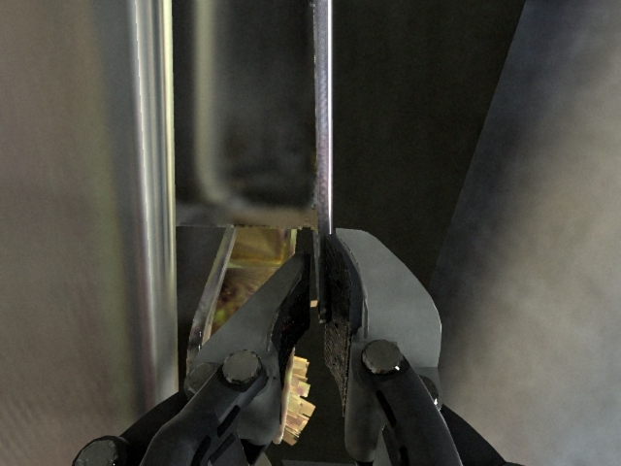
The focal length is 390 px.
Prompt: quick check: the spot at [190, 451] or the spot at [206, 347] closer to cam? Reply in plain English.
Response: The spot at [190, 451] is nearer the lens.

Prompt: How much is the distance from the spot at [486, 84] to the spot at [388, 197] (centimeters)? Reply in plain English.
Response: 18.6cm or so.

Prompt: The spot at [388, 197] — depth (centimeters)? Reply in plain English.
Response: That's 55.5cm.

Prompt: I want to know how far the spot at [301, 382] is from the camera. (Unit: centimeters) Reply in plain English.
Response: Estimated at 16.5cm.

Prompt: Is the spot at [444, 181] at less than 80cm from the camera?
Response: Yep.

